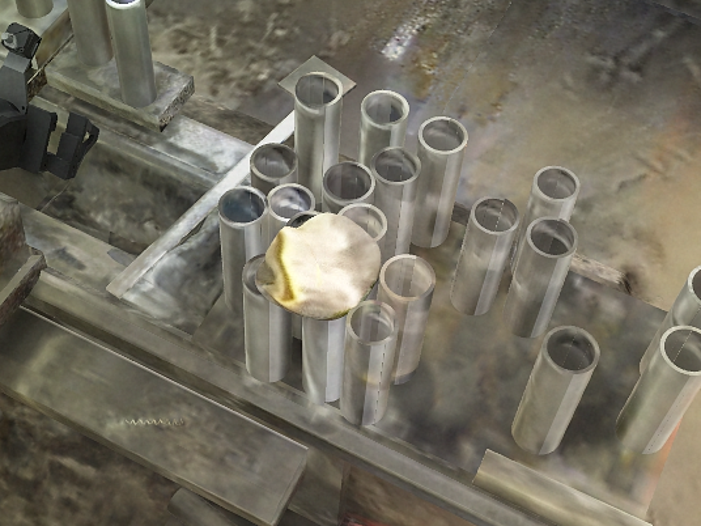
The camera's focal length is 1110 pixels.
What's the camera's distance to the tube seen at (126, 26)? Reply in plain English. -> I'd estimate 1268 mm.
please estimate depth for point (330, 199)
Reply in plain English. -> It's roughly 1121 mm from the lens.
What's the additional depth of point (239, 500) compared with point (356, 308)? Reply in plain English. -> Point (239, 500) is farther by 180 mm.
